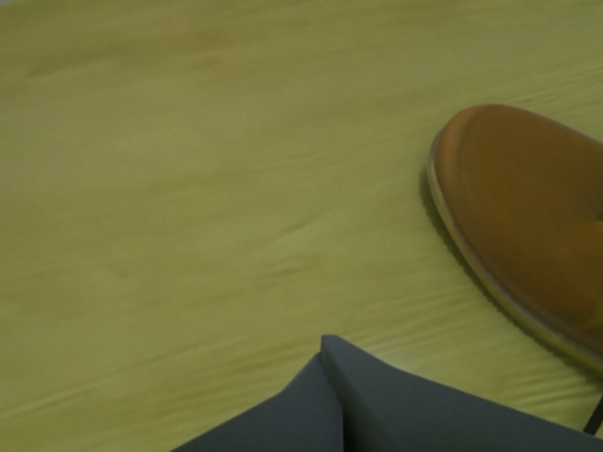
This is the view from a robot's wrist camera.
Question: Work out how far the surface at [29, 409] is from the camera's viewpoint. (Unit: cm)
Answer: Roughly 35.1cm from the viewpoint.

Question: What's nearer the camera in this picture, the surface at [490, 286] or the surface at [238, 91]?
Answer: Should be the surface at [490, 286].

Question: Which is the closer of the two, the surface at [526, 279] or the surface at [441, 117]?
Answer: The surface at [526, 279] is in front.

